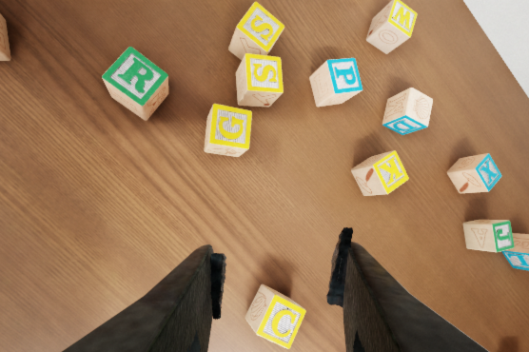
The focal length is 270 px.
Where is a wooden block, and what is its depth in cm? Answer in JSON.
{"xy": [401, 109], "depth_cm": 25.3}
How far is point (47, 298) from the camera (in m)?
0.175
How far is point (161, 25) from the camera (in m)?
0.213
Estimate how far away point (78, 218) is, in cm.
18.4
